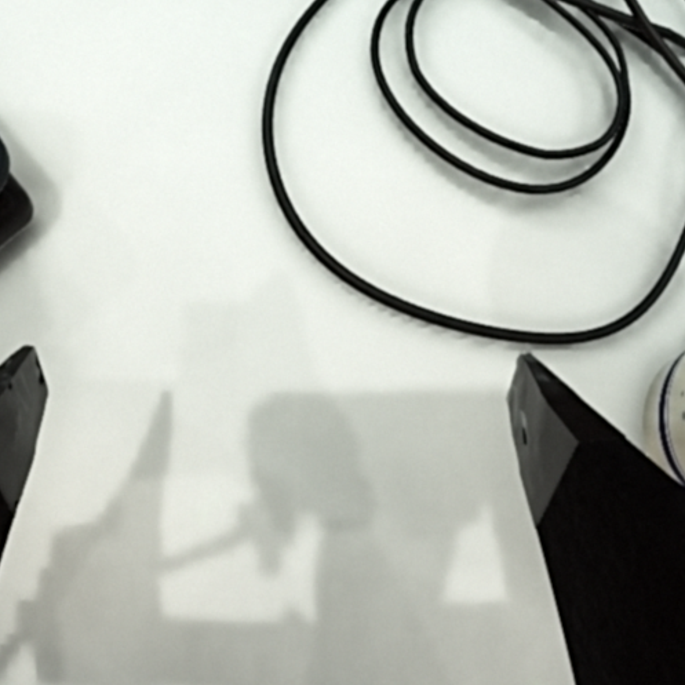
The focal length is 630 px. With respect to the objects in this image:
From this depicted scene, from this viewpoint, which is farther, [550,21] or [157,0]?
[550,21]

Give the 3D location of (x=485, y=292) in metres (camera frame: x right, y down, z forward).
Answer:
(0.047, -0.015, 0.203)

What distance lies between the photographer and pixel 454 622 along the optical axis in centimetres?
17.7

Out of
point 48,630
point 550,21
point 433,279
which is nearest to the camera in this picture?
point 48,630

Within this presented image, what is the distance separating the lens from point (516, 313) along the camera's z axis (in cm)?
20.3

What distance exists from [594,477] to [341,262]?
0.415 feet

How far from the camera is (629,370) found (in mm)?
204

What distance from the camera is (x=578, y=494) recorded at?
0.299ft

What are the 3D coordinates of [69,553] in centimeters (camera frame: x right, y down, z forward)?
(-7.6, 6.4, 16.5)

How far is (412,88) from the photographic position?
21.9cm

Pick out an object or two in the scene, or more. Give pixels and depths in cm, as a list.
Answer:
- black power adapter cord [622,108]: 21.1 cm

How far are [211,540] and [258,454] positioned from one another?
2.9cm

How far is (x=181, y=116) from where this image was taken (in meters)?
0.20

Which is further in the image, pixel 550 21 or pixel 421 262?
pixel 550 21

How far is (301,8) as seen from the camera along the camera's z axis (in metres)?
0.22

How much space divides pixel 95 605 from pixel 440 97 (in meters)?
0.20

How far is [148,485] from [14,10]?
7.46 inches

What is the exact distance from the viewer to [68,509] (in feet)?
0.55
